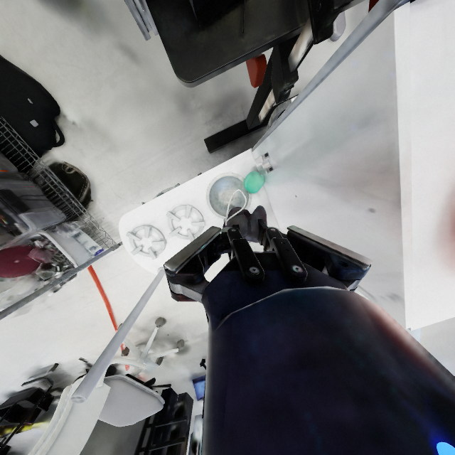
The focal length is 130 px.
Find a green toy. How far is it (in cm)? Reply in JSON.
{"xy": [250, 185], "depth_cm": 40.9}
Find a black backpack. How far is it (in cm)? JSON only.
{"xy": [33, 98], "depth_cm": 64.8}
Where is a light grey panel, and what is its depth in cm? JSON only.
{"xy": [343, 52], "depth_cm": 10.3}
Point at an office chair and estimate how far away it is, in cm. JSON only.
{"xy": [120, 389], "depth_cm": 83.7}
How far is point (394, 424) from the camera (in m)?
0.021
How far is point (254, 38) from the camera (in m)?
0.156
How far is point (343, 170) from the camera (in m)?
0.146
